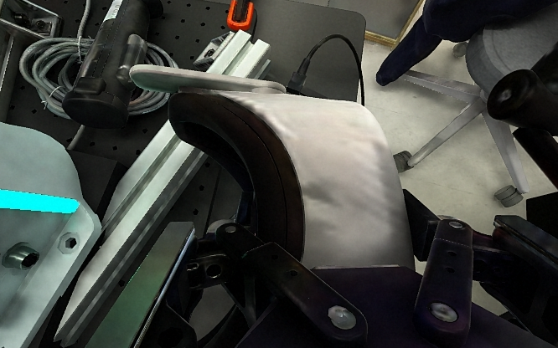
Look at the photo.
Find the distance between the grey cable at [62, 44] and the camera. [metres] Reply in plain English. That's 0.31 metres.
Compared with the point at [449, 130], is the black cylinder at [133, 8] farther from the camera? No.
How far is the point at [70, 124] from me, looking through this camera in metres? Reply in plain English. Its depth is about 0.31 metres.
From where the camera is, is the point at [66, 237] the more distant one compared to the point at [214, 8]? No.
How much is the distance from the black cylinder at [133, 8] to the grey cable at [62, 44] in metres? Reply in plain English. It's about 0.08 metres.
Give me the depth of the point at [200, 104]. [metres] Reply in plain English. Somewhere near 0.16 metres.
Does the camera see the point at [270, 231] from a shorter distance than the point at [415, 111]? Yes.
